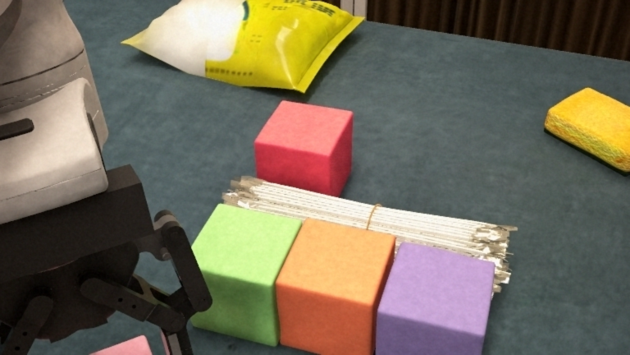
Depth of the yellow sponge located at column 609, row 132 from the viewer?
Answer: about 26.8 in
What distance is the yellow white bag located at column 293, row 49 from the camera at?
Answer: about 31.2 in
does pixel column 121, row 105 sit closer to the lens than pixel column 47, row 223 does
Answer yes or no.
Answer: no
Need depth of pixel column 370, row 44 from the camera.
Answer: about 34.9 in
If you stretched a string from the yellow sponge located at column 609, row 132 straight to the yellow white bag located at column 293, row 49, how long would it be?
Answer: about 13.5 in
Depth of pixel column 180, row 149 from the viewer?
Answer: about 28.6 in
